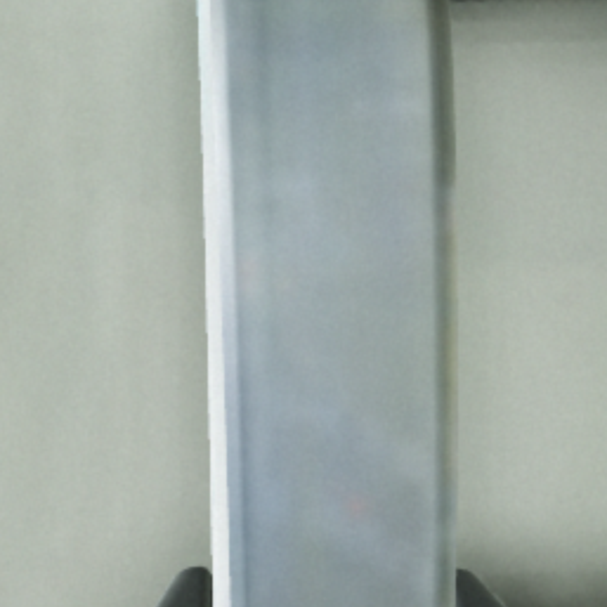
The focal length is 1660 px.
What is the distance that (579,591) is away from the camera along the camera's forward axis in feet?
0.321

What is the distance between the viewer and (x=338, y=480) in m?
0.063

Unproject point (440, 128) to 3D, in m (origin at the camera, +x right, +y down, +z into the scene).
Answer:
(0.005, -0.006, 0.062)

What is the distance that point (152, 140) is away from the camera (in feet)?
0.298

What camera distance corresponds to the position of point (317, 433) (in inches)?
2.46

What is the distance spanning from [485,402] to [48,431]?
0.082 feet

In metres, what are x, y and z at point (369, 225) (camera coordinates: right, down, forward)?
(0.002, -0.003, 0.062)

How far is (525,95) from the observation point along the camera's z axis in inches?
3.63

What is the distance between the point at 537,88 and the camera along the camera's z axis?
0.092m

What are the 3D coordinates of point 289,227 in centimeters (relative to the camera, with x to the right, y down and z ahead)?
(-0.1, -0.3, 6.1)

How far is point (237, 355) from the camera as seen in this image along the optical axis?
62mm

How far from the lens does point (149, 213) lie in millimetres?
92

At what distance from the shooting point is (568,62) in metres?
0.092
